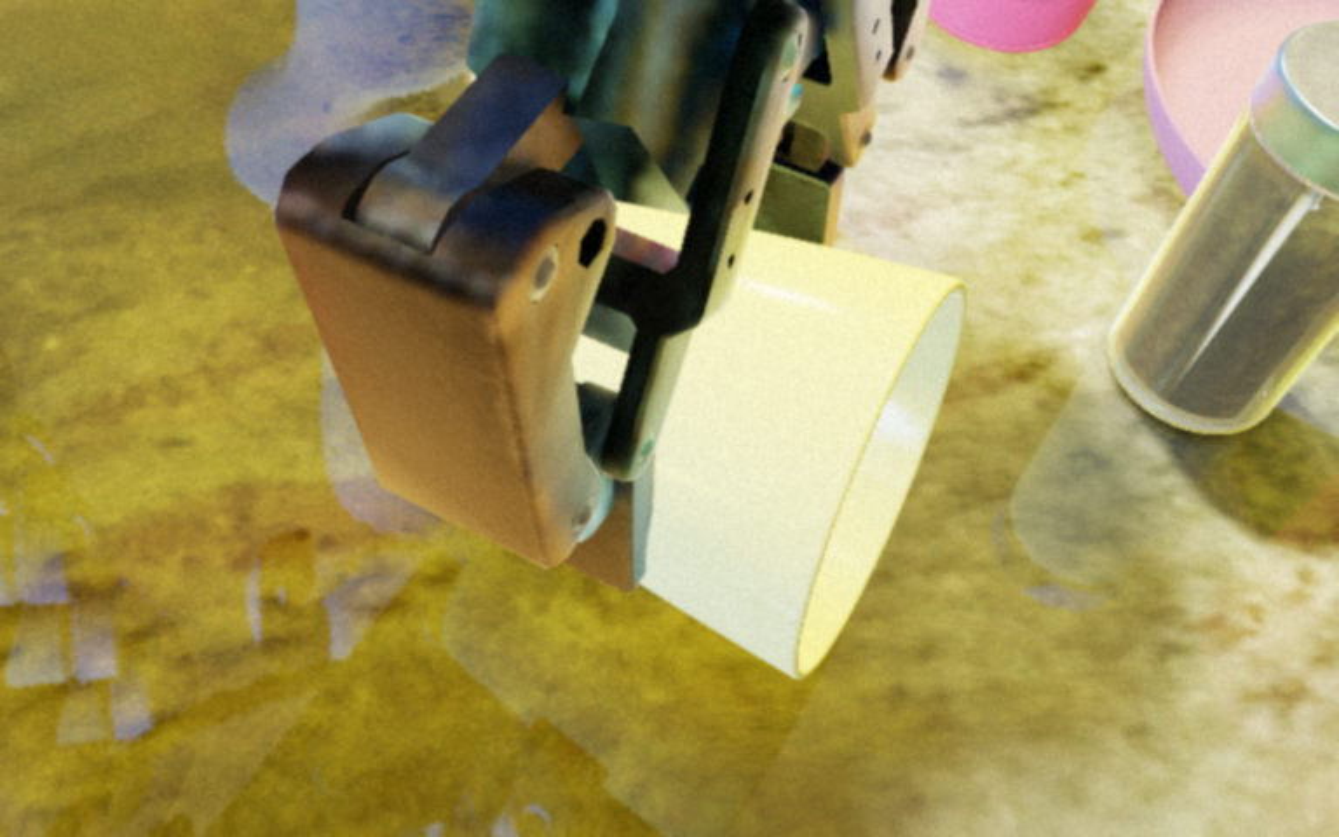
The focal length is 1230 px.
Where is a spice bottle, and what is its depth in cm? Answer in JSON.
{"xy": [1277, 309], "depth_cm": 26.8}
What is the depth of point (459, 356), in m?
0.124
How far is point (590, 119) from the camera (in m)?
0.132
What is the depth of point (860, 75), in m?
0.186
